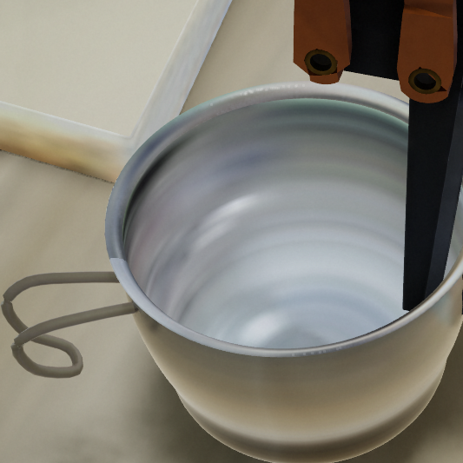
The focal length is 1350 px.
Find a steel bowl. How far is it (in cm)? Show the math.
Location: (310, 363)
Edge pixels: (109, 196), (460, 328)
Size in pixels = sqrt((460 - 109)^2 + (328 - 196)^2) = 375 px
Physical size ≈ 8.3 cm
Distance = focal length * physical size / size in pixels = 1350 * 8.3 / 375 = 29.9 cm
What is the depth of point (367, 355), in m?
0.276
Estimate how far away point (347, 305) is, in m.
0.352
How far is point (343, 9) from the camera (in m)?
0.234
